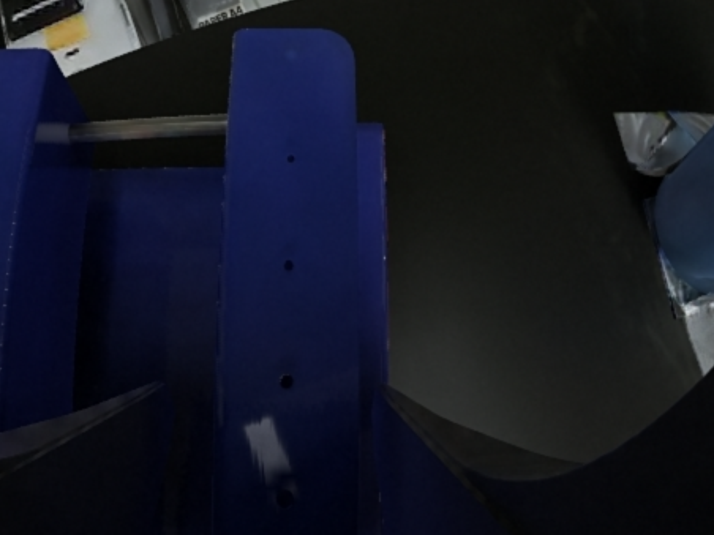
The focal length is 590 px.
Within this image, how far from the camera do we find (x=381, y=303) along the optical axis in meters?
0.153

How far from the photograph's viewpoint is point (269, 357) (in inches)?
4.04

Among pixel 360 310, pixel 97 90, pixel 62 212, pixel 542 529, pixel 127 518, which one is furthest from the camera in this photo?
pixel 97 90

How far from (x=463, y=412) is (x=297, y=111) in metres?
0.116

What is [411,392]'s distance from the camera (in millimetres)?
186

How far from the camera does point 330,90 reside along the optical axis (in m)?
0.117

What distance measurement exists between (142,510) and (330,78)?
0.096 metres

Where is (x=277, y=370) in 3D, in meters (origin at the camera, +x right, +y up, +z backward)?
(-0.014, -0.018, -0.102)

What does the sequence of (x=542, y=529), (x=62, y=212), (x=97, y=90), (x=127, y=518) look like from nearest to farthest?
(x=542, y=529) < (x=127, y=518) < (x=62, y=212) < (x=97, y=90)

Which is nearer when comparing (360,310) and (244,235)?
(244,235)

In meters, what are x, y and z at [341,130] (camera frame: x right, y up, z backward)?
(-0.003, 0.027, -0.115)

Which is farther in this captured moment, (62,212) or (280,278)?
(62,212)

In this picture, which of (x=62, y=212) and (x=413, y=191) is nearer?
(x=62, y=212)

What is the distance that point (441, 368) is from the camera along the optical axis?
0.189 m

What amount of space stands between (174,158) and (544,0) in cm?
16.8

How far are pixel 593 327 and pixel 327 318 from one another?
12.9 centimetres

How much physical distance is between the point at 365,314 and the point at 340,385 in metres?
0.050

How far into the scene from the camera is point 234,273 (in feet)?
0.345

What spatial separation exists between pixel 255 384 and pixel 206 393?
83 millimetres

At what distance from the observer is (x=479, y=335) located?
0.193 m

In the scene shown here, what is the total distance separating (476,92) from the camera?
214 mm

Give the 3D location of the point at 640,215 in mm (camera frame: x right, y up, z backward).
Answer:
(110, 20, -211)

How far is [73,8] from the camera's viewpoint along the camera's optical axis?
842mm
